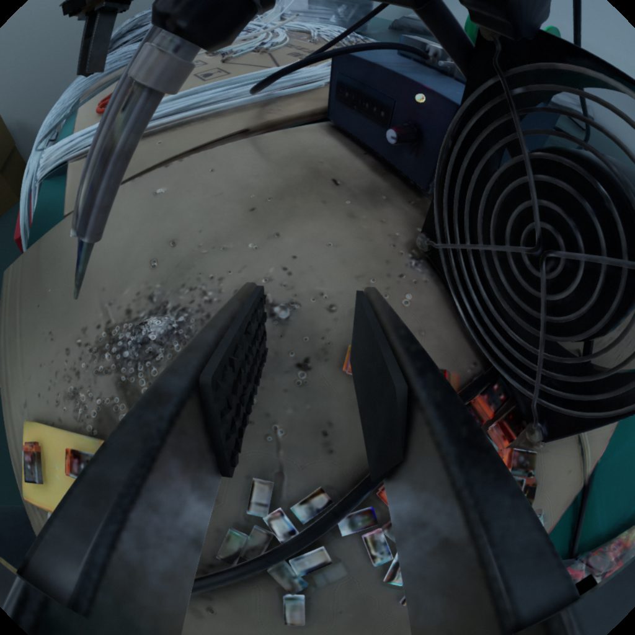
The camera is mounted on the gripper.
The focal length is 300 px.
> camera to the small rectangular block at (379, 557) distance pls
Measure in m.
0.080 m
> distance pixel (594, 239) and the small rectangular block at (379, 557)
Measure in m.
0.123 m
> How far into the scene is the black power cord at (301, 538), counting from the camera? Measure in m.
0.079 m
> Estimate the real-world distance between the black power cord at (301, 538) and pixel (502, 242). Measure in m.
0.126 m
> I want to know how far pixel (265, 34) is from the camera. Measure in m.
0.365 m
